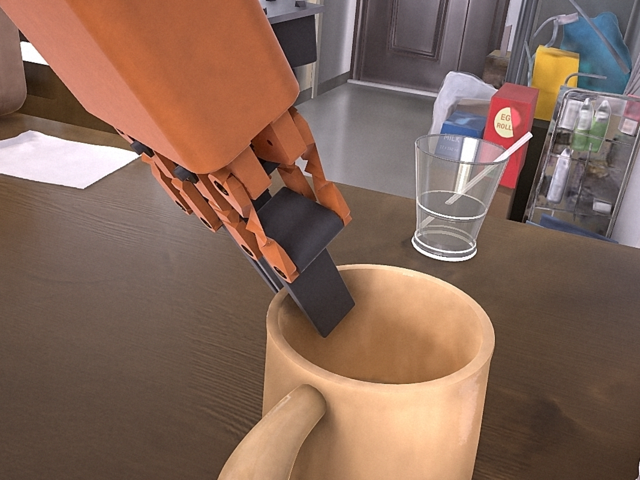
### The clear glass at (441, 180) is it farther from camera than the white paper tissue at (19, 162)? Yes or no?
No.

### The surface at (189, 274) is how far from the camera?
48.9 centimeters.

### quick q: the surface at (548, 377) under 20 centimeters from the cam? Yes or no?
No.

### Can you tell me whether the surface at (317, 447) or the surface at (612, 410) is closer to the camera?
The surface at (317, 447).

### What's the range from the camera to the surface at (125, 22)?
12.5 centimeters.

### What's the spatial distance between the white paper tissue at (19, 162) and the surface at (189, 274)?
32.2 centimeters.

